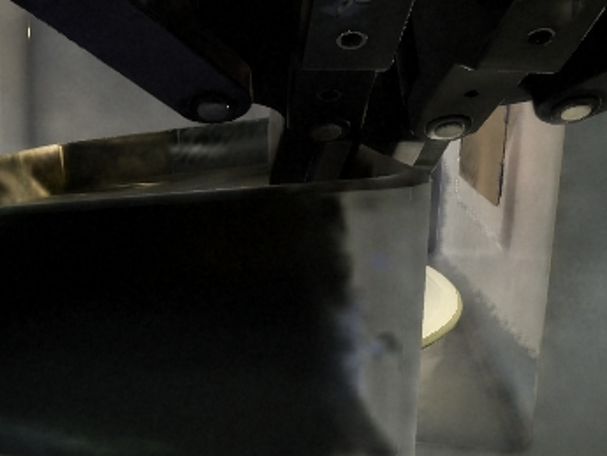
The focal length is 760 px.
<question>Can you see whether the point at (x=572, y=4) or the point at (x=442, y=208) is farther from the camera?</question>
<answer>point at (x=442, y=208)</answer>
<question>What distance separates the point at (x=245, y=354) from the camera (millimetres)? Digits only.</question>
<answer>117</answer>
<question>Does the point at (x=62, y=173) appear closer to the camera than the point at (x=222, y=201) in this picture?</question>
<answer>no</answer>
<question>Which is farther out, the point at (x=226, y=69) or the point at (x=440, y=361)?</question>
<answer>point at (x=440, y=361)</answer>
<question>How far is the point at (x=222, y=201) away from the point at (x=62, y=173) (millimetres)? Digits only.</question>
<answer>157</answer>
<question>What is the true 3D distance from the point at (x=440, y=361) to the point at (x=572, y=4) (millimetres)? Digits only.</question>
<answer>236</answer>
